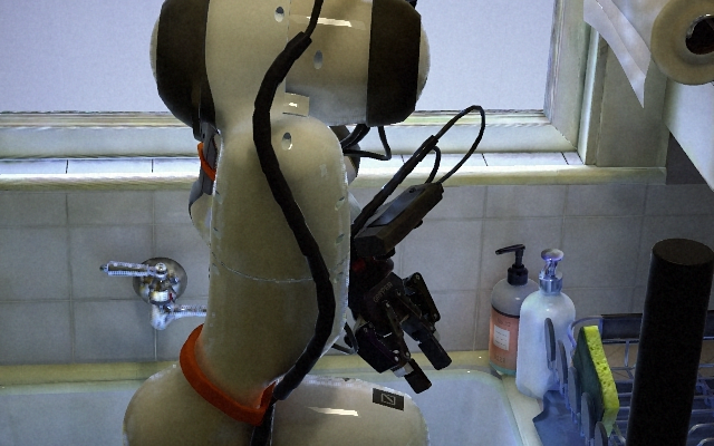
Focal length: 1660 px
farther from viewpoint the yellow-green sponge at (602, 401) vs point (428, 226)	point (428, 226)
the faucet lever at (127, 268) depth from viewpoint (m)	2.08
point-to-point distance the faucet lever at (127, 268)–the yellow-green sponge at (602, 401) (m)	0.62
